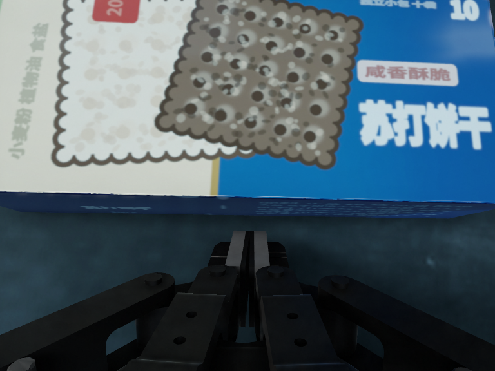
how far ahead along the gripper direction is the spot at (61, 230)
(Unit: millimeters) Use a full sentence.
The approach depth from the fingertips to the spot at (61, 230) is about 27 mm.
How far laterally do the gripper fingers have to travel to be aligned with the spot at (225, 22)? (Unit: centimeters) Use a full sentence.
The left/right displacement of the spot at (225, 22) relative to the tool tip is 1.1 cm left.
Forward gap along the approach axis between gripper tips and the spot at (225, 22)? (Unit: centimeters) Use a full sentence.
Along where the gripper points, the separation between its tips and the spot at (225, 22) is 2.4 cm.
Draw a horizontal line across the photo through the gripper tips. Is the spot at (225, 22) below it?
No.
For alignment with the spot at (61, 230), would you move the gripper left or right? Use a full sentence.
In this image, the spot at (61, 230) sits on the gripper's left.
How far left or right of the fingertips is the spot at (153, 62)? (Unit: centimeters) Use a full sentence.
The side-to-side move that centers the gripper on the spot at (153, 62) is 3.9 cm left.
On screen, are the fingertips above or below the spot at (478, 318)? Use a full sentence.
The fingertips appear above the spot at (478, 318) in the image.
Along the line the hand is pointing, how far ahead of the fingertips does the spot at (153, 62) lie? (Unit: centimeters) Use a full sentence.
For the fingertips to be even with the spot at (153, 62), the arm must advance 1.3 cm.
